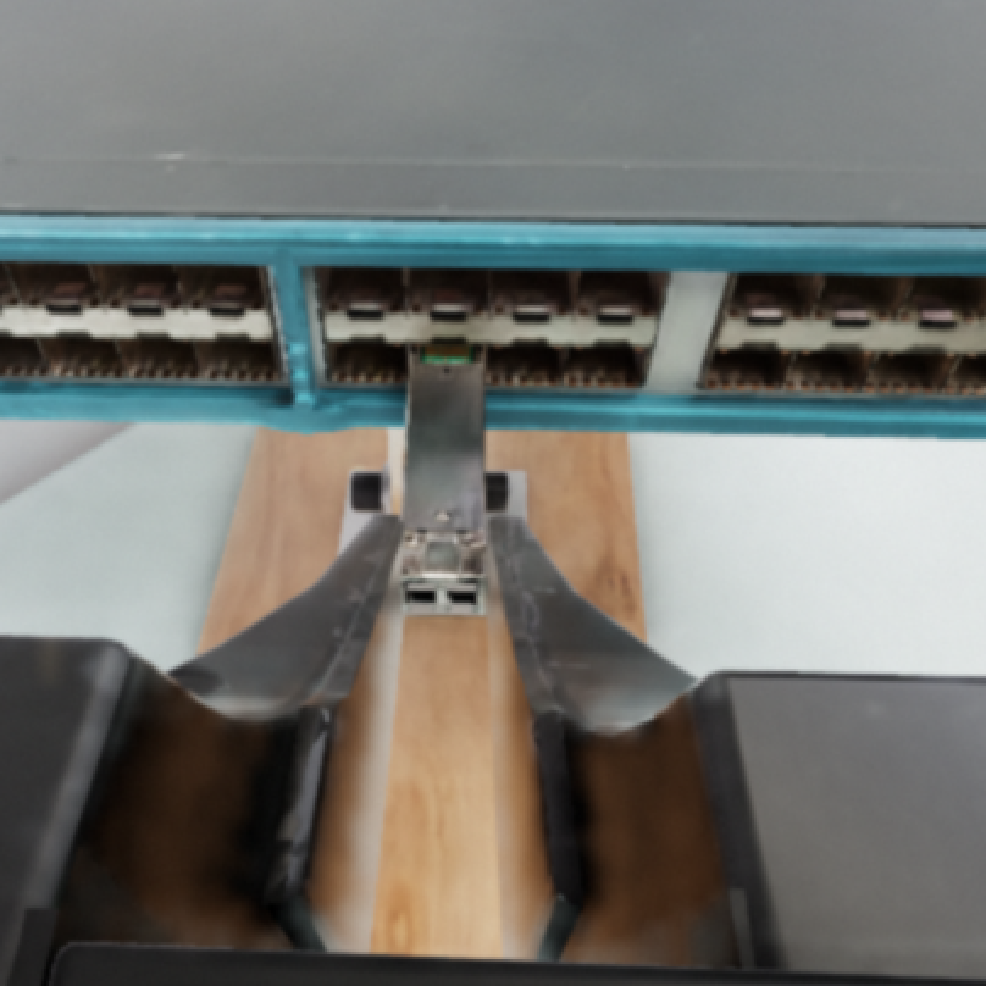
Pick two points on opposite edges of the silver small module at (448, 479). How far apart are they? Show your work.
True span ≈ 1.3 cm
Endpoints: (403, 479), (485, 479)
Span in the image = 485 − 403 = 82 px
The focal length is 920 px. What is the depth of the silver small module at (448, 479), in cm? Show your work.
Distance = focal length × true span / span in the image = 920 × 1.3 / 82 = 14.6 cm
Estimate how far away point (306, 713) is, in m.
0.07
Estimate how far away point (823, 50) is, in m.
0.18
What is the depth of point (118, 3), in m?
0.20
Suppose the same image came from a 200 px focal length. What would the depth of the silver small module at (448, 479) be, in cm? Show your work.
Distance = focal length × true span / span in the image = 200 × 1.3 / 82 = 3.2 cm
